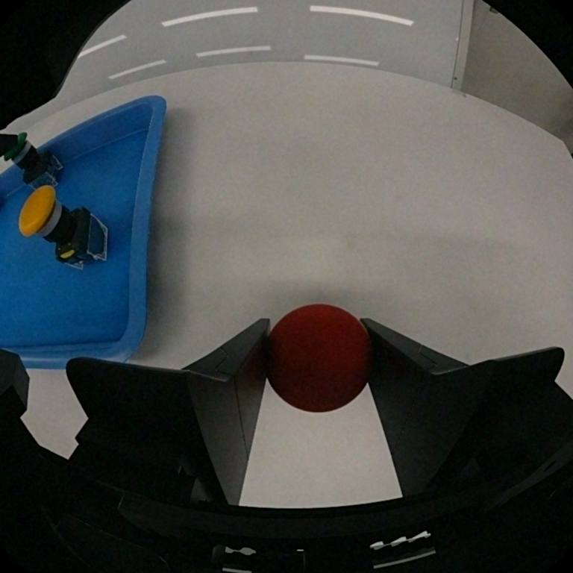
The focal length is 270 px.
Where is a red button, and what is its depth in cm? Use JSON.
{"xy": [314, 365], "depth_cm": 8.5}
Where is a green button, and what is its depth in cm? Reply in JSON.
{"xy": [46, 163], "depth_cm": 19.4}
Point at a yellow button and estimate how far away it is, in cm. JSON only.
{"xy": [89, 242], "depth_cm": 16.9}
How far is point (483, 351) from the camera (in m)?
0.168
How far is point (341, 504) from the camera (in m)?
0.143
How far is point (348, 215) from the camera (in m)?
0.199
